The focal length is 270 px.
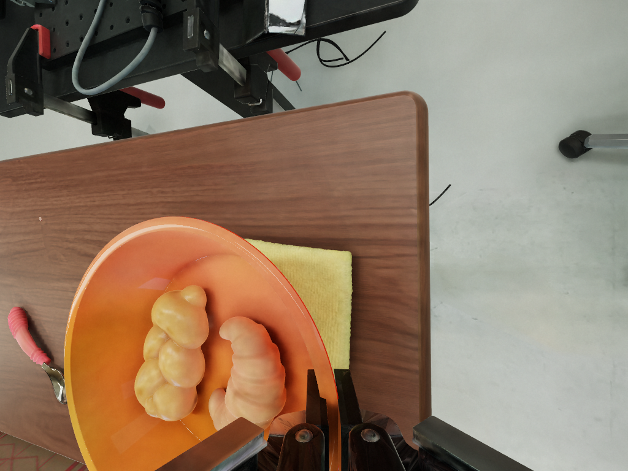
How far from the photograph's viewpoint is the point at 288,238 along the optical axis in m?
0.210

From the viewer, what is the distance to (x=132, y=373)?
6.89 inches

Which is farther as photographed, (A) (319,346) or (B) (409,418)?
(B) (409,418)

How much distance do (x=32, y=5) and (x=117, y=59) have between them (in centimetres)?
15.6

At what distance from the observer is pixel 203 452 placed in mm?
67

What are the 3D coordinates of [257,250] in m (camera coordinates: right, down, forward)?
(-0.023, 0.006, 0.110)

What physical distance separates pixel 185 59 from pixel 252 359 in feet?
1.001

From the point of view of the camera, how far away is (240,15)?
0.854 ft

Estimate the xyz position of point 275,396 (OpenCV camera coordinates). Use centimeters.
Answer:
(-1.9, 7.9, 13.2)

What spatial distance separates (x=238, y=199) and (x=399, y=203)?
0.419ft

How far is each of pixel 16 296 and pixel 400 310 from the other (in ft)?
1.456

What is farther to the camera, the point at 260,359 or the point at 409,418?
the point at 409,418

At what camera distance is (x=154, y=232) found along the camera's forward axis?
0.130 metres

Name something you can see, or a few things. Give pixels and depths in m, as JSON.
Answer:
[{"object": "coiled grey cable", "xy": [79, 56], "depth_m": 0.303}, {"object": "black cylinder", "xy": [153, 19], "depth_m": 0.262}, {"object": "lumpy braided toy", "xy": [162, 390], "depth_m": 0.150}, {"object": "toy croissant", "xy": [251, 382], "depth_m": 0.130}, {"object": "spoon", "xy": [18, 316], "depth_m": 0.309}, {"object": "grey chair", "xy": [619, 141], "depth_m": 0.649}]

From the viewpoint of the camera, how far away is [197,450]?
67 millimetres

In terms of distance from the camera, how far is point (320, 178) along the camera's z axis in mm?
201

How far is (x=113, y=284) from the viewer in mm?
157

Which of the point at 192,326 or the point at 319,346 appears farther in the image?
the point at 192,326
